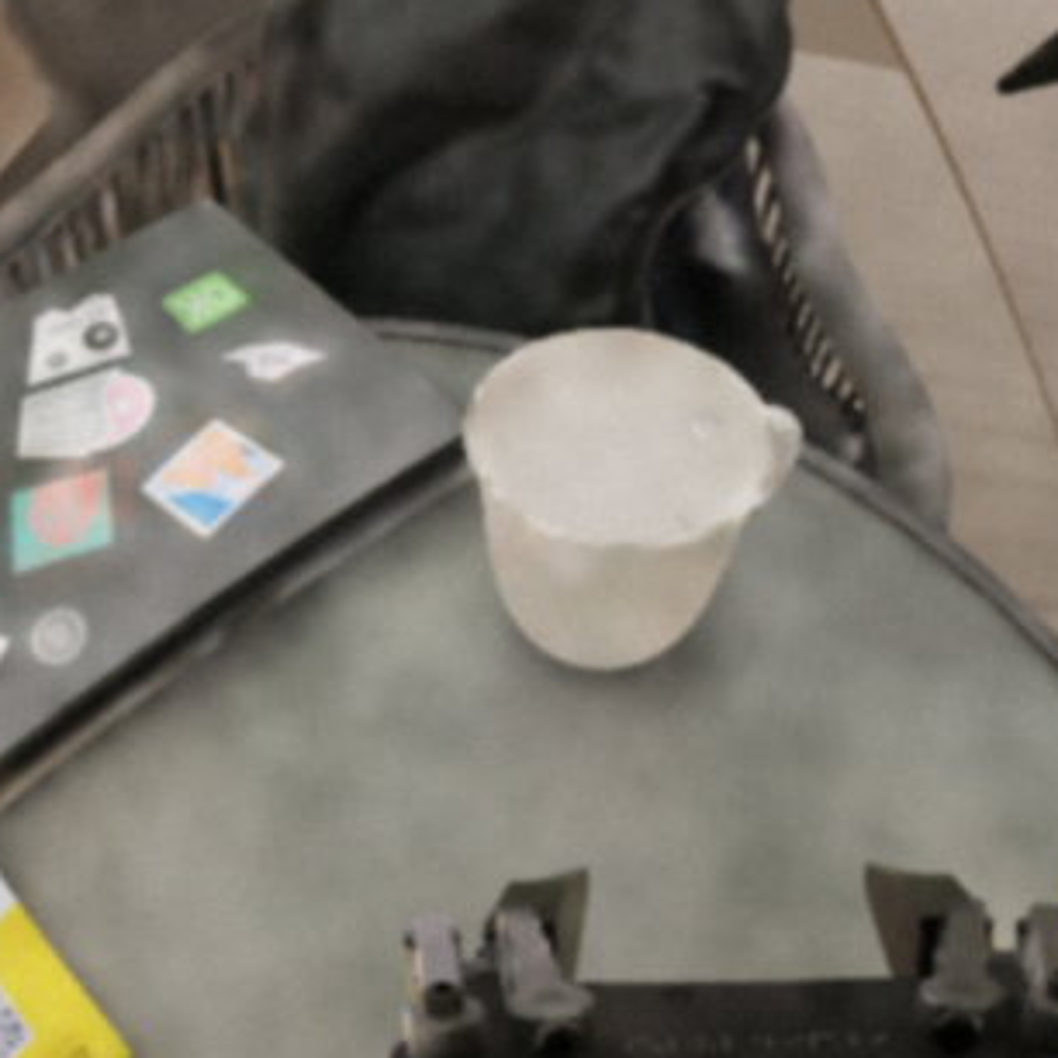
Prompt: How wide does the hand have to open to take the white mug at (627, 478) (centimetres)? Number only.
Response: 9.3

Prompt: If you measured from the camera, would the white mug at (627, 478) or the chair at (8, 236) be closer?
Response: white mug

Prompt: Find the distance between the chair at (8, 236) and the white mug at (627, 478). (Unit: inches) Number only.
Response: 19.0

